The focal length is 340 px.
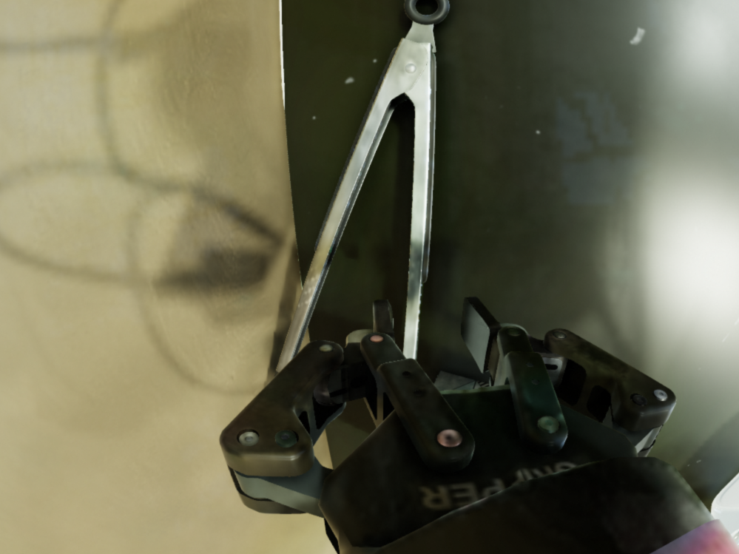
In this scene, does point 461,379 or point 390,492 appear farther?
point 461,379

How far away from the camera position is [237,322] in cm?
20.8

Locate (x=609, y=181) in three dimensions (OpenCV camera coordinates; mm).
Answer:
(123, -49, 142)

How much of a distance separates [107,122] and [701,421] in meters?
0.402

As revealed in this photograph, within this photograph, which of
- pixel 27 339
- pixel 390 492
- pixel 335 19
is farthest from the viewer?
pixel 335 19

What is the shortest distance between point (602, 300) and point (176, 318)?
0.238 m

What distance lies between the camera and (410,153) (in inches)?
7.25

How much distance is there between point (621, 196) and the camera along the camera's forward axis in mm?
142

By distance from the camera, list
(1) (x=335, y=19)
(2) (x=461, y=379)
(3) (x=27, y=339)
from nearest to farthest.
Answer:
(3) (x=27, y=339) < (1) (x=335, y=19) < (2) (x=461, y=379)

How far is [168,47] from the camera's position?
0.398 feet

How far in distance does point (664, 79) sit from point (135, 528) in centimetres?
37.8

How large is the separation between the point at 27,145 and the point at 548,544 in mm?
177

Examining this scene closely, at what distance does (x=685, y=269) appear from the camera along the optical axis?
13.6cm

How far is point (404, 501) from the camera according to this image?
6.0cm

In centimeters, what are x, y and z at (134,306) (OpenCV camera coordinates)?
(-11.3, 1.4, 13.8)

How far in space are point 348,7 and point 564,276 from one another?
200 millimetres

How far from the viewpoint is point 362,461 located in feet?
0.234

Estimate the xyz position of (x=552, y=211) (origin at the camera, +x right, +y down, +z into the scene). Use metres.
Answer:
(0.097, -0.035, 0.162)

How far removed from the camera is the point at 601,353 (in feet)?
0.340

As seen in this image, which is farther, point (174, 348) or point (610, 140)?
point (174, 348)

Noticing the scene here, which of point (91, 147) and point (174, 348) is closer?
point (91, 147)

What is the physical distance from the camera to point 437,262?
0.671 feet

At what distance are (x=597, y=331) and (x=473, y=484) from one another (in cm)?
16.1
